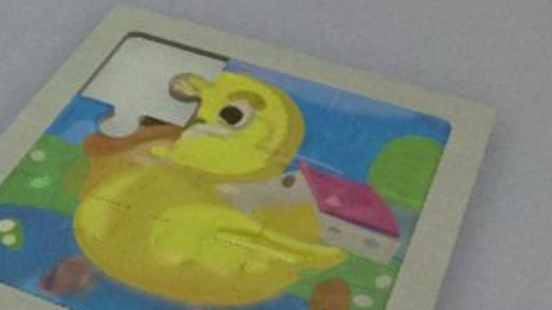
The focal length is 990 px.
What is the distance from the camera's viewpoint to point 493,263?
0.719 feet

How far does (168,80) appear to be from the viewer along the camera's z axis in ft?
0.827

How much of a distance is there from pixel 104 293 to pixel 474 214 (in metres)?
0.087

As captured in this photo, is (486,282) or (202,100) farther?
(202,100)

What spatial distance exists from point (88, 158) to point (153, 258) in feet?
0.111

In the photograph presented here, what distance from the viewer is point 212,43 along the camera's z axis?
261 mm

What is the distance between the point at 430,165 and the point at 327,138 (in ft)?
0.082

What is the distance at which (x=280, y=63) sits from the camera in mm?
257

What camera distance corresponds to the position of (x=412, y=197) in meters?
0.225

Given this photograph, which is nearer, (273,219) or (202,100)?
(273,219)

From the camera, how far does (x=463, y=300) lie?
0.211 meters

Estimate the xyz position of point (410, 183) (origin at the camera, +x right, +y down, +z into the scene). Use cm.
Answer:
(3.1, 0.7, 22.8)

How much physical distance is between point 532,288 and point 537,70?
7.7cm

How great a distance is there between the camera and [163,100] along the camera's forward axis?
0.246m

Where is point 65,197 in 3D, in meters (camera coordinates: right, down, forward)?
(-0.047, 0.009, 0.218)

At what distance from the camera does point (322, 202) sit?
22.2 centimetres

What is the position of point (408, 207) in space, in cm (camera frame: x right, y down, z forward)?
(3.0, 1.2, 22.3)

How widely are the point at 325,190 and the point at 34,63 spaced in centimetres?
8.8

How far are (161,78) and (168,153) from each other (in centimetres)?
3.0

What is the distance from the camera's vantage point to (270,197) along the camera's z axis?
0.222 m
